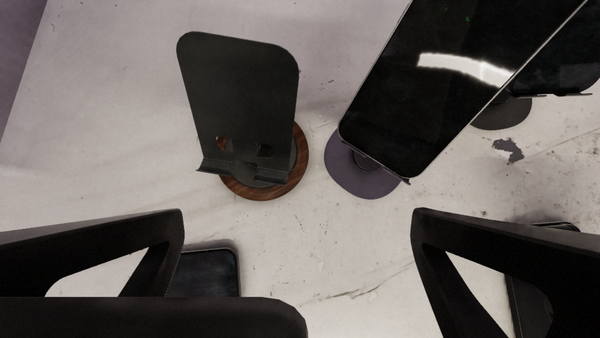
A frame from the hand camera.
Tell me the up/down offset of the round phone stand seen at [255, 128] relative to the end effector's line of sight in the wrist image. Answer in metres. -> up by 0.025
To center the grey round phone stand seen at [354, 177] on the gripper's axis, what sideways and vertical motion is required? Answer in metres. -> right by 0.056, down by 0.036
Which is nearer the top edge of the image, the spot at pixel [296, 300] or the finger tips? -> the finger tips
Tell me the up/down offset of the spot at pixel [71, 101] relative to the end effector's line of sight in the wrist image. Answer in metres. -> up by 0.034
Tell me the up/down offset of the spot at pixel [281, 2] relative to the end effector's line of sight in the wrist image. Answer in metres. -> up by 0.139
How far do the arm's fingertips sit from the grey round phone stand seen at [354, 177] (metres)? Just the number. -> 0.160
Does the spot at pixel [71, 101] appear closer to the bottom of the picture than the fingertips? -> no
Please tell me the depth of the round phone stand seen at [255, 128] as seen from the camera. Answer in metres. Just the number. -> 0.172
